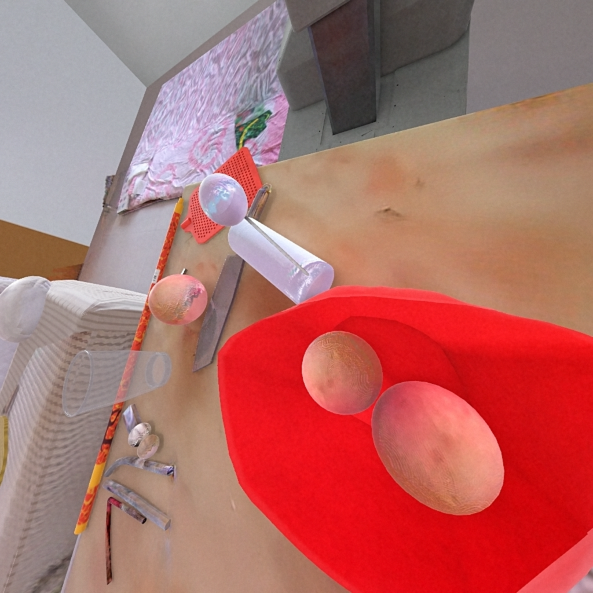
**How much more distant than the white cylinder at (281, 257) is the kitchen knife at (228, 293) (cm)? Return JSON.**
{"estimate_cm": 8.3}

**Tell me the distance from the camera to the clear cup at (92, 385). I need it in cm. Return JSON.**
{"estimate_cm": 20.4}

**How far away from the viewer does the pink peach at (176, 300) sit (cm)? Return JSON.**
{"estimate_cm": 23.2}

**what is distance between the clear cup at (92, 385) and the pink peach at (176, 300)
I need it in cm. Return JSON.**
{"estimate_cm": 12.8}

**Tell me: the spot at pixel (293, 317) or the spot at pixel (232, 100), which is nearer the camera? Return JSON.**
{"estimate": "spot at pixel (293, 317)"}

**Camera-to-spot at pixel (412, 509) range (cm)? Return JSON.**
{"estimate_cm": 11.8}

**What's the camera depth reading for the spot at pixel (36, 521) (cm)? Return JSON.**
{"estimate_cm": 51.5}

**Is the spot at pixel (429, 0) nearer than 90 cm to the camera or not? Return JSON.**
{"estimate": true}

